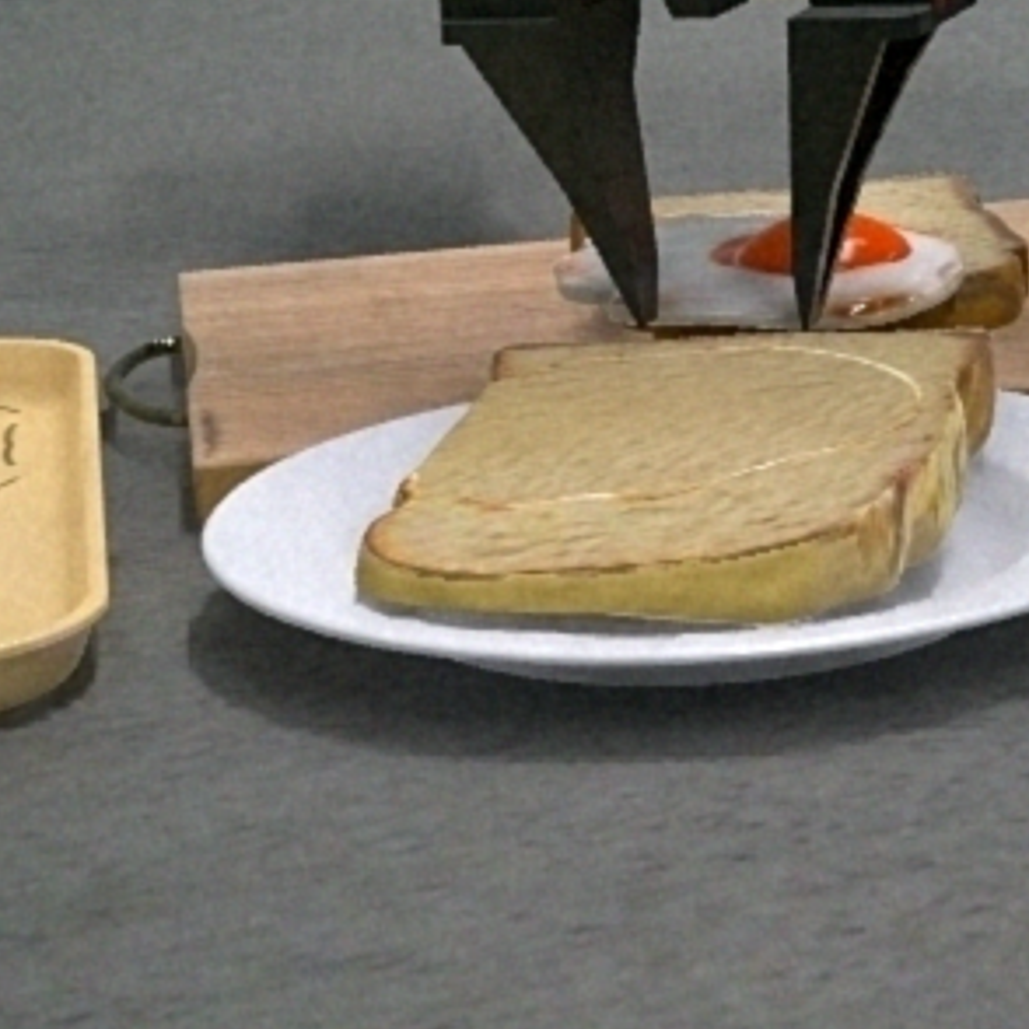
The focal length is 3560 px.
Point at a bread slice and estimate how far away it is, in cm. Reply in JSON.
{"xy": [712, 519], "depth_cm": 68.7}
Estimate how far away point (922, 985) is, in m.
0.540
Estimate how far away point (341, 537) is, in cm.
74.1
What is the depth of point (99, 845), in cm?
62.0
